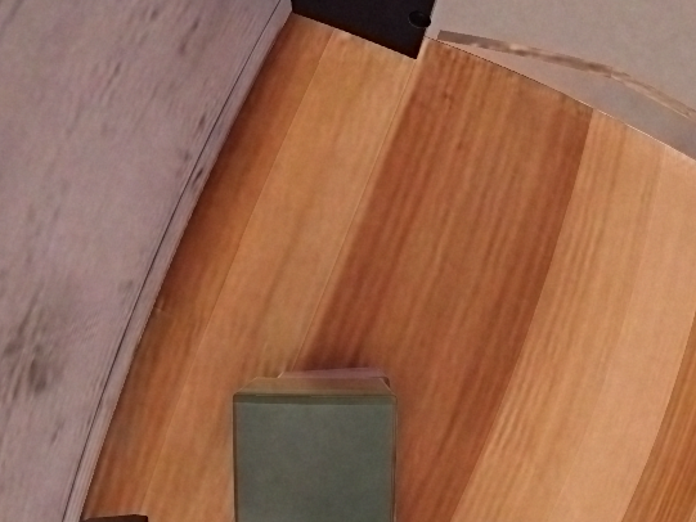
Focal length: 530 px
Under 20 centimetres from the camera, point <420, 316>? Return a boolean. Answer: true
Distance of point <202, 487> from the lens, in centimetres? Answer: 14.4 centimetres
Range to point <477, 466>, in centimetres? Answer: 14.7 centimetres
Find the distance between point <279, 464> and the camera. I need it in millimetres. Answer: 90 millimetres
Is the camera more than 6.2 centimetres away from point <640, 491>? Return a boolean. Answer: true
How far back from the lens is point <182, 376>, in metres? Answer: 0.148 metres
